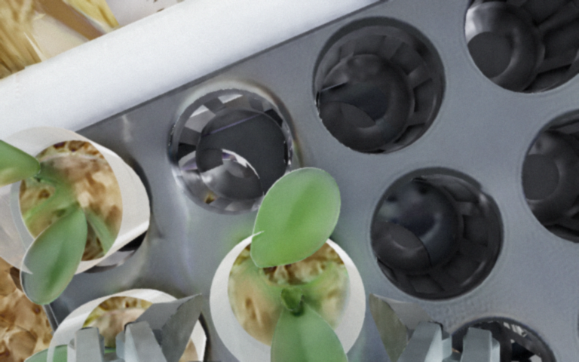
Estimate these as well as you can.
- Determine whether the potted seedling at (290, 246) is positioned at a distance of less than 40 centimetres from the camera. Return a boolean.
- true
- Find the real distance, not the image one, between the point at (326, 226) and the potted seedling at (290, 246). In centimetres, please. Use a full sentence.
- The direct distance between the point at (326, 226) and the potted seedling at (290, 246) works out to 2.1 centimetres.
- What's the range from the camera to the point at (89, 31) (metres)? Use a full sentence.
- From the lens, the point at (89, 31) is about 0.261 metres away.
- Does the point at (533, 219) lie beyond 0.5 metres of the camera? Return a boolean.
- false
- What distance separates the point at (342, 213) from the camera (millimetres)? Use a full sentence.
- The point at (342, 213) has a depth from the camera of 211 millimetres.
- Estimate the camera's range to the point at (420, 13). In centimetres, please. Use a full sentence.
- The point at (420, 13) has a depth from the camera of 20.6 centimetres.
